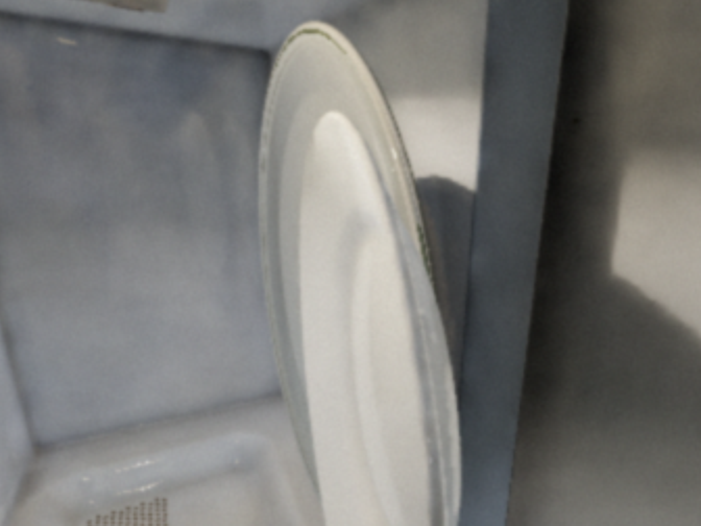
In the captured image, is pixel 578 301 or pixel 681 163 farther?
pixel 578 301

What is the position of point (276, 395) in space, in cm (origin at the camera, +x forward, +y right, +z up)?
(43.8, -5.7, -11.9)

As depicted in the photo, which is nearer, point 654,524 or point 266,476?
point 654,524

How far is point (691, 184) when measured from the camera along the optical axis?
110 mm

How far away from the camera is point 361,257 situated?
195mm

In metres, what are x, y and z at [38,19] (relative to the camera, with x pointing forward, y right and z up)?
(0.330, -0.167, 0.137)

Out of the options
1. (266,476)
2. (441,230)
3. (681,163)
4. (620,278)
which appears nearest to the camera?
(681,163)

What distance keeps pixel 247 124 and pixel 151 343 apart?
0.178 meters

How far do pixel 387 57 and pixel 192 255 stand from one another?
249 millimetres

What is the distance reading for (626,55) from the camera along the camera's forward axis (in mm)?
127

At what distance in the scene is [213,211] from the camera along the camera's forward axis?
38.6cm

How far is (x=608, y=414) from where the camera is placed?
0.142 m

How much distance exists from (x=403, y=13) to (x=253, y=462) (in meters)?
0.326

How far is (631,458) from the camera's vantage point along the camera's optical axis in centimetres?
13.4

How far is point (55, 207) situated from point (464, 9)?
308mm

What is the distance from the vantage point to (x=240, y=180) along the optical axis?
1.266ft

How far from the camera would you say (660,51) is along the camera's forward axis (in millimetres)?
117
